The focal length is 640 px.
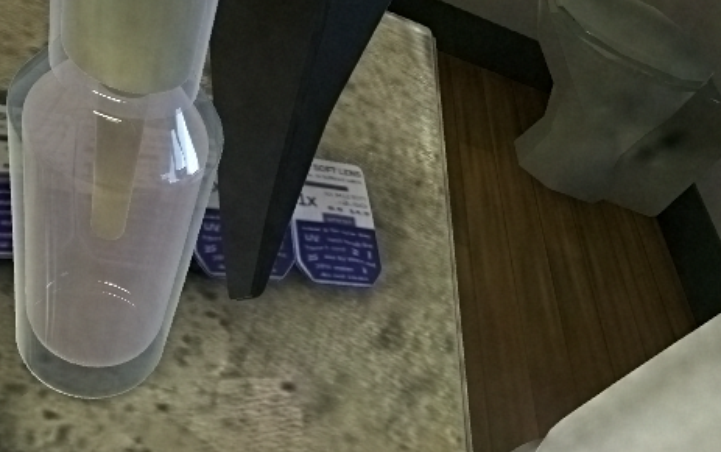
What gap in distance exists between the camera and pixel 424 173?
0.24 metres

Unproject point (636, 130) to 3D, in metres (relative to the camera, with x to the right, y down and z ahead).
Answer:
(0.749, -0.247, 1.886)

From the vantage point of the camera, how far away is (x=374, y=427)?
160 millimetres

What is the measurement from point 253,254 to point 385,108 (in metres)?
0.16

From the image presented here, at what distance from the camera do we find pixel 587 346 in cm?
162.2

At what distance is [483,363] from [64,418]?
1378 millimetres

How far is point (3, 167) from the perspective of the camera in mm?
153

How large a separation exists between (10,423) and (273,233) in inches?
2.81

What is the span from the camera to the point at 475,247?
5.604 ft

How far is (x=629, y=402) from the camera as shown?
5.6 centimetres

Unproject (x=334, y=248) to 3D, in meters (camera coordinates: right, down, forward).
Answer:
(-0.009, 0.008, 0.191)

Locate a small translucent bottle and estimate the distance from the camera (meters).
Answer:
(83, 165), 0.088 meters

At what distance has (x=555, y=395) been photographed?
57.60 inches

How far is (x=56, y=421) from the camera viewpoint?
129 mm
